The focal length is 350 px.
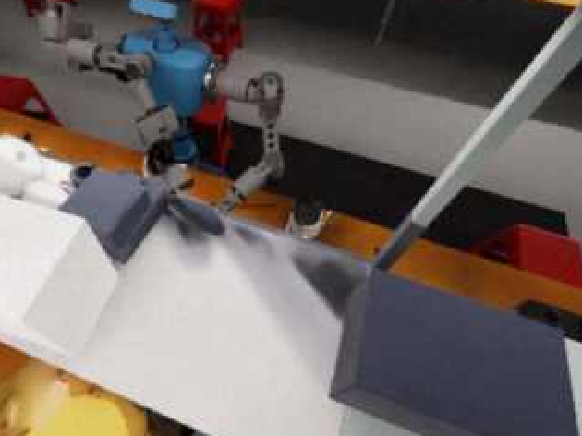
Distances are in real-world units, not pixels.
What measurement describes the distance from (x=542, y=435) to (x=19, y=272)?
0.755m

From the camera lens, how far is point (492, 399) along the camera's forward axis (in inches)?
22.44

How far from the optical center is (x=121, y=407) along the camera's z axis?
36.75 inches

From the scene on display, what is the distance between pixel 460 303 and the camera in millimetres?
645

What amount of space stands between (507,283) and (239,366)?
1.113 metres

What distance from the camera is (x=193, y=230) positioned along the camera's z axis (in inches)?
30.97

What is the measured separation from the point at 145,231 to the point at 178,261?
0.100 meters

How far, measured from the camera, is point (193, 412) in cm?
59.8

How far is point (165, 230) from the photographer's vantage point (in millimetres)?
773

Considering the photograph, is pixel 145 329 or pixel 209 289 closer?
pixel 145 329

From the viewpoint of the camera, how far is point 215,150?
6.999 feet

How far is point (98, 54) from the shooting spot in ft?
3.272

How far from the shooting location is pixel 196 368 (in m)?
0.636

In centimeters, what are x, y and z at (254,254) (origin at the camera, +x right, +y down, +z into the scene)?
(-10.4, 8.0, 78.5)

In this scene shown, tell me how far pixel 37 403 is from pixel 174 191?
28.30 inches

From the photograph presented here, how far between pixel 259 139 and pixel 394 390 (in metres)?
2.278

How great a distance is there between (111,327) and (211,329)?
0.194m

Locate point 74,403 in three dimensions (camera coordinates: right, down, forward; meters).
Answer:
(-0.630, 0.525, 0.910)

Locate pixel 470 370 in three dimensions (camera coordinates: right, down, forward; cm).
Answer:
(24.4, 22.4, 58.7)
